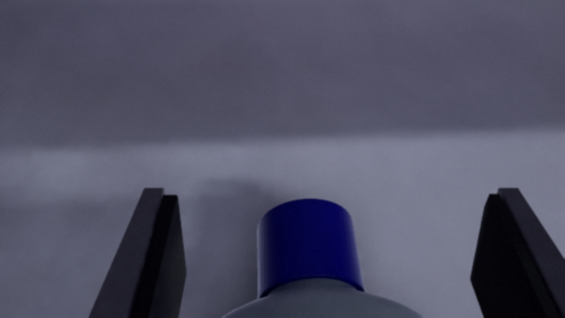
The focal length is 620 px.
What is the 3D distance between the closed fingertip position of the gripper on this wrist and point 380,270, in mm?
133

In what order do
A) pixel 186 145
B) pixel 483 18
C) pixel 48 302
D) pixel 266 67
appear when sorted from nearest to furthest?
pixel 48 302 → pixel 186 145 → pixel 266 67 → pixel 483 18

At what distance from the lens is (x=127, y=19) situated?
36.5 cm

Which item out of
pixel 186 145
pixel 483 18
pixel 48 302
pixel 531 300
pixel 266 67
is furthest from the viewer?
pixel 483 18

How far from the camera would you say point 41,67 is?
13.34 inches

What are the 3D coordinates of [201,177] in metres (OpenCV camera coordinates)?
(-0.038, 0.009, 0.292)

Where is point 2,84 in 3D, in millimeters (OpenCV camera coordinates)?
(-150, -40, 330)

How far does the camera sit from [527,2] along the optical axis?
1.242ft

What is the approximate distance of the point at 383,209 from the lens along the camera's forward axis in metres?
0.281

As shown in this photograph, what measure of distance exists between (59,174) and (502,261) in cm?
22.8

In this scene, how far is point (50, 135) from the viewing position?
308mm

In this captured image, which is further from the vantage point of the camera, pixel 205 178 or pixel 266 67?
pixel 266 67

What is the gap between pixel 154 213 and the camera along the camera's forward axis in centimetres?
12.2

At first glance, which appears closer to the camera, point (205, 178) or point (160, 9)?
point (205, 178)

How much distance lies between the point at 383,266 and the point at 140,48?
185 mm

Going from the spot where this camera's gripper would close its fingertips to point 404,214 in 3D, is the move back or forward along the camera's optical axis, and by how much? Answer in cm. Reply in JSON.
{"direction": "forward", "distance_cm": 14.4}

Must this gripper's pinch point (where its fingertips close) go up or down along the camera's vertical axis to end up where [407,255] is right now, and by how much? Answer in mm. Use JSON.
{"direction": "down", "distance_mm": 25}

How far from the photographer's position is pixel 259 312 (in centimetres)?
19.7

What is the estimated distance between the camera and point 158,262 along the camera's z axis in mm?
111

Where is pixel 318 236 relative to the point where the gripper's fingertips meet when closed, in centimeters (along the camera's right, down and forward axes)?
(0.2, 1.1, 8.4)

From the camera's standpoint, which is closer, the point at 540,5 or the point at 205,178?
the point at 205,178

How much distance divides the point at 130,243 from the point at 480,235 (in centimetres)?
7.3

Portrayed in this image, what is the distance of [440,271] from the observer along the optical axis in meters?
0.261

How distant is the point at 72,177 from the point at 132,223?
7.30 inches

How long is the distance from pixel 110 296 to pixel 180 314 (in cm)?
15.0

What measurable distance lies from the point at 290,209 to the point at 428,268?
0.073m

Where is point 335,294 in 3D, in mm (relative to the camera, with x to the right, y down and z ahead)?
(17, 44, 202)
